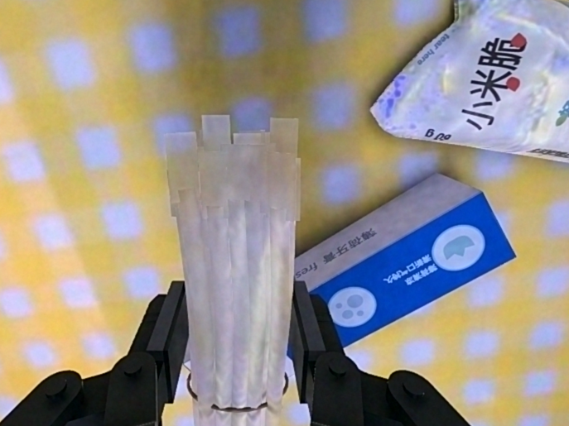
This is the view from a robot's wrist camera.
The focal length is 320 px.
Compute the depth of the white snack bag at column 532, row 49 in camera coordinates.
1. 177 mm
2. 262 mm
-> 1
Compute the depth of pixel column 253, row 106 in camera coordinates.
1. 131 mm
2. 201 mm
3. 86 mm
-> 2
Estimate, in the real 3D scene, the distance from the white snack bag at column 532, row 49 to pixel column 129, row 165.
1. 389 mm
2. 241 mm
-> 2
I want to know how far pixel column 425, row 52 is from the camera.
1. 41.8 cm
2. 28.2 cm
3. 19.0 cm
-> 3
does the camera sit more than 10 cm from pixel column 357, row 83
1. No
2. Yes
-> 2
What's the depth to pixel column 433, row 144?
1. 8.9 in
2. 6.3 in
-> 1
